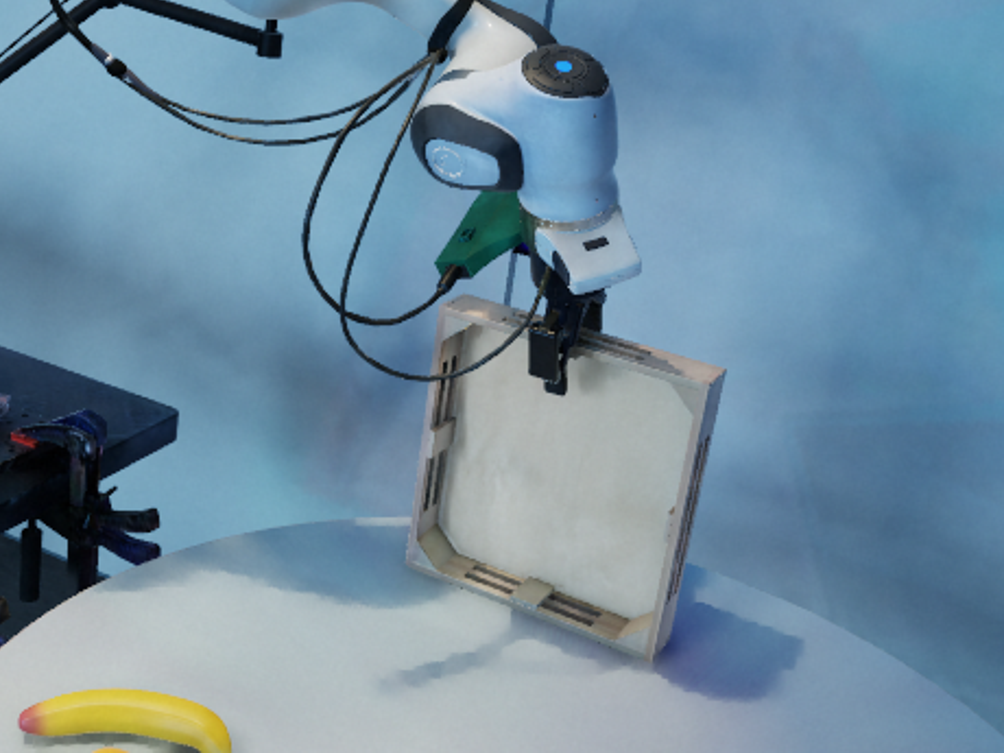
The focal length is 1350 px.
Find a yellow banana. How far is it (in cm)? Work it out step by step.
Pixel: (125, 703)
Opposite edges: (30, 706), (224, 726)
Size in the image = √((224 − 30)² + (726 − 706)²) = 195 px
Real size ≈ 16.0 cm
Distance = focal length × real size ÷ size in the image = 1350 × 16.0 ÷ 195 = 110.8 cm
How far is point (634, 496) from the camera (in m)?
1.34
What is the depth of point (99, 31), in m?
2.39
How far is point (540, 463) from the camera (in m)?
1.39
